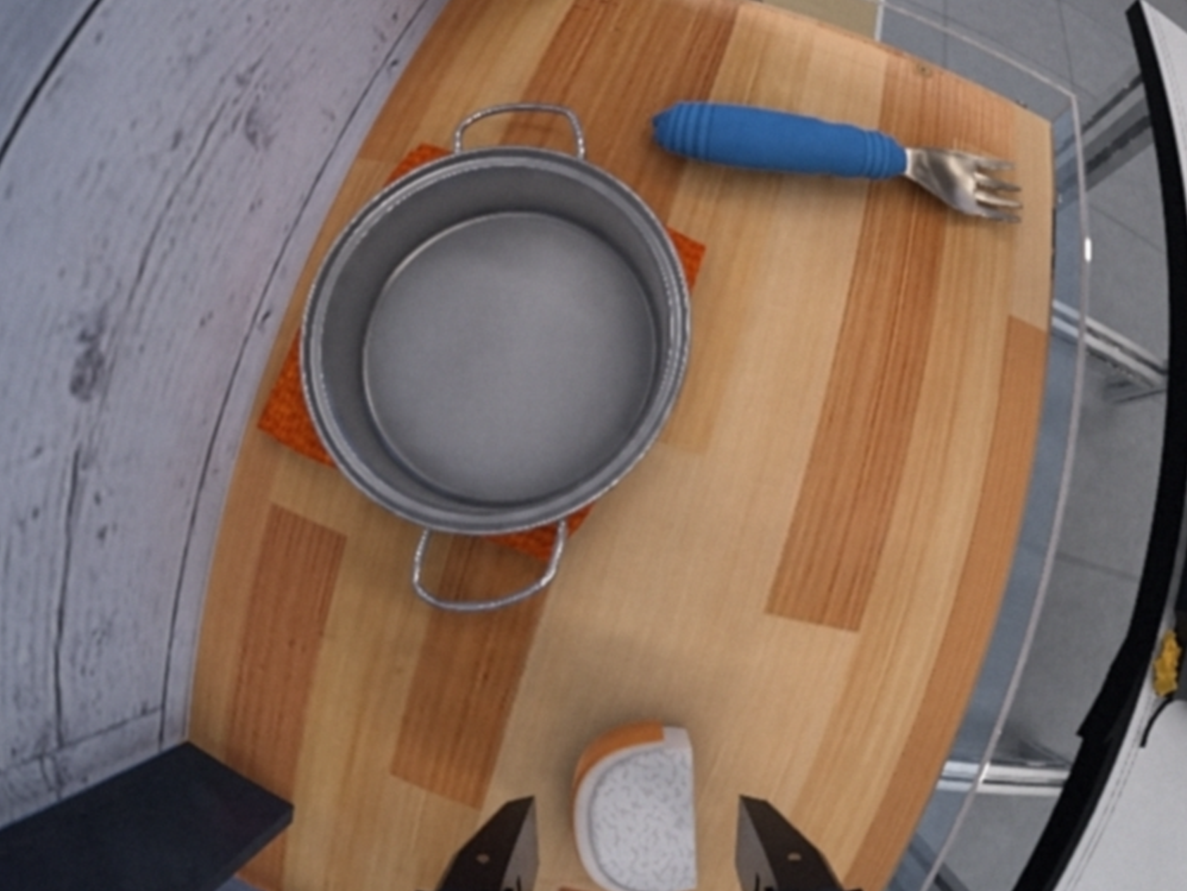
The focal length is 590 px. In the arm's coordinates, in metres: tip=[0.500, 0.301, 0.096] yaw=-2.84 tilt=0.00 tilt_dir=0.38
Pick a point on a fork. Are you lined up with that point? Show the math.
Fork: pixel (858, 149)
Where the gripper would land: (637, 825)
Gap right in the picture ≈ 0.071 m
Gap up in the picture ≈ 0.206 m
Picture right, in the arm's axes = (cos(yaw), sin(yaw)) = (cos(-2.84), sin(-2.84)) = (-0.955, -0.297)
Picture up, in the arm's axes = (-sin(yaw), cos(yaw)) = (0.297, -0.955)
Move = gap right × picture right + gap up × picture up = 0.071 × (-0.955, -0.297) + 0.206 × (0.297, -0.955) = (-0.007, -0.218) m
Target = tip + move = (0.500, 0.301) + (-0.007, -0.218) = (0.493, 0.083) m
Distance to move = √((-0.007)² + (-0.218)²) = 0.218 m
Lined up (within 0.02 m)? 0.218 ≥ 0.02, so no
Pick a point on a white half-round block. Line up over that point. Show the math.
White half-round block: pixel (634, 764)
Where the gripper would land: (637, 825)
Gap right in the picture ≈ -0.002 m
Gap up in the picture ≈ 0.021 m
Picture right, in the arm's axes = (cos(yaw), sin(yaw)) = (cos(-2.84), sin(-2.84)) = (-0.955, -0.297)
Picture up, in the arm's axes = (-sin(yaw), cos(yaw)) = (0.297, -0.955)
Move = gap right × picture right + gap up × picture up = -0.002 × (-0.955, -0.297) + 0.021 × (0.297, -0.955) = (0.008, -0.019) m
Target = tip + move = (0.500, 0.301) + (0.008, -0.019) = (0.508, 0.282) m
Distance to move = √(0.008² + (-0.019)²) = 0.021 m
Lined up before moving (within 0.02 m)? 0.021 ≥ 0.02, so no
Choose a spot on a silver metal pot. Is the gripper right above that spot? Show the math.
Silver metal pot: pixel (440, 385)
Where the gripper would land: (637, 825)
Gap right in the picture ≈ -0.060 m
Gap up in the picture ≈ 0.128 m
Picture right, in the arm's axes = (cos(yaw), sin(yaw)) = (cos(-2.84), sin(-2.84)) = (-0.955, -0.297)
Picture up, in the arm's axes = (-sin(yaw), cos(yaw)) = (0.297, -0.955)
Move = gap right × picture right + gap up × picture up = -0.060 × (-0.955, -0.297) + 0.128 × (0.297, -0.955) = (0.095, -0.104) m
Target = tip + move = (0.500, 0.301) + (0.095, -0.104) = (0.595, 0.197) m
Distance to move = √(0.095² + (-0.104)²) = 0.141 m
Lined up (within 0.02 m)? 0.141 ≥ 0.02, so no
